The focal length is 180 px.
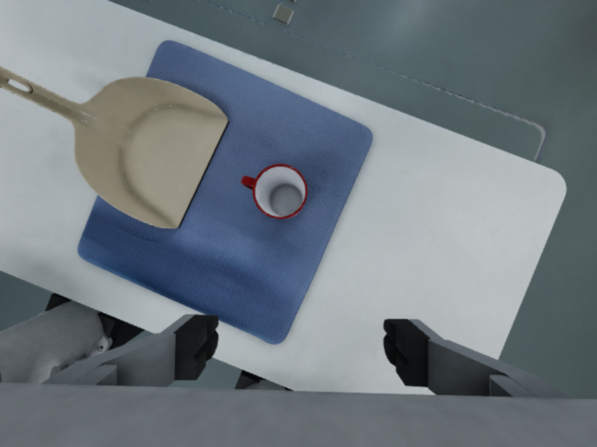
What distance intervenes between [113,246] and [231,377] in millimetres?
1169

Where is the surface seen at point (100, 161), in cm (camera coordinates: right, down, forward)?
(-32.7, -10.3, 29.0)

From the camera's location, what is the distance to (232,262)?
31.7 centimetres

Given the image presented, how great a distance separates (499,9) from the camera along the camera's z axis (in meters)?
1.022

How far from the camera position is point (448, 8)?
1028 millimetres

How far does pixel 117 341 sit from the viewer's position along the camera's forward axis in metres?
0.479

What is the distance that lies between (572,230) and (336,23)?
1842mm

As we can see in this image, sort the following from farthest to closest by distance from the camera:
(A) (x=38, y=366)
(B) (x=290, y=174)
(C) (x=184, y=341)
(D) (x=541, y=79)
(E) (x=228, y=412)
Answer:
(D) (x=541, y=79), (A) (x=38, y=366), (B) (x=290, y=174), (C) (x=184, y=341), (E) (x=228, y=412)

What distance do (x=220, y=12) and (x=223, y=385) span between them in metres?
2.261

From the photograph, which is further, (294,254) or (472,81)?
(472,81)

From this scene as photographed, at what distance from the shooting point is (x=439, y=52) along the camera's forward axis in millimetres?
1030

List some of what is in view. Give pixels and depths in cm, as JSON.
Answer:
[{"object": "beige dustpan", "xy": [133, 154], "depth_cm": 31.6}, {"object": "red cup", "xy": [288, 185], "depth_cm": 30.9}]

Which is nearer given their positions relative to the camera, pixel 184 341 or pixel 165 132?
pixel 184 341

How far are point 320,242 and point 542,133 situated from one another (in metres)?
1.654

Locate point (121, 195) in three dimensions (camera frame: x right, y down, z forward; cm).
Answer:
(-30.3, -4.9, 30.1)

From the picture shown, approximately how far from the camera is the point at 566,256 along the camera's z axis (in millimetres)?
1024

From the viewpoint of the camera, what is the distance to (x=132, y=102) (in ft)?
0.956

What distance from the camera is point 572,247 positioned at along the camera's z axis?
3.355ft
